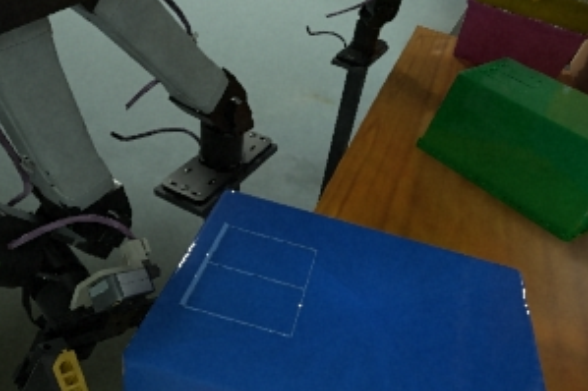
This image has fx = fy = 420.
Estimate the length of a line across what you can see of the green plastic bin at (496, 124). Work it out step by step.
Physical span ≈ 24.0 cm
Edges: (499, 200), (568, 86)
Span in pixels = √((568 − 499)² + (200 − 86)²) = 133 px
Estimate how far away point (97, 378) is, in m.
1.283
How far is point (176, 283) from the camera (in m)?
0.301
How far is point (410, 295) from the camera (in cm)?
33.3
